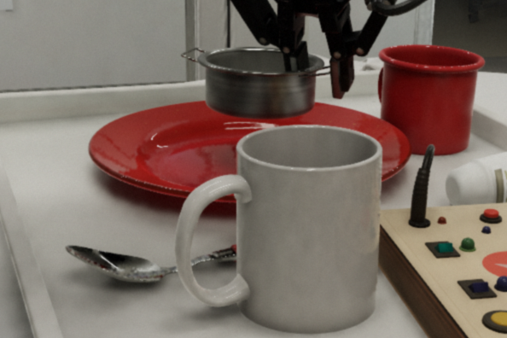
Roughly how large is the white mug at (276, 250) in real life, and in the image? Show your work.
Actual size ≈ 11.9 cm
Edge pixels: (273, 329), (281, 126)
Size in the image = √((281 − 273)² + (329 − 126)²) = 203 px
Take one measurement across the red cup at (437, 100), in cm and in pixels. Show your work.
Actual size ≈ 8.3 cm
Edge pixels: (379, 97), (473, 102)
Size in the image = √((473 − 379)² + (102 − 97)²) = 94 px
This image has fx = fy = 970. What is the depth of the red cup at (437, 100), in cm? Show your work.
Distance = focal length × actual size / size in the image = 970 × 8.3 / 94 = 85.6 cm
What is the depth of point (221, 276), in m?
0.599
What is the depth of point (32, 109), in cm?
88.6
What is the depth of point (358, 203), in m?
0.516
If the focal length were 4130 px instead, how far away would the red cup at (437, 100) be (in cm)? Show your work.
Distance = focal length × actual size / size in the image = 4130 × 8.3 / 94 = 364.7 cm
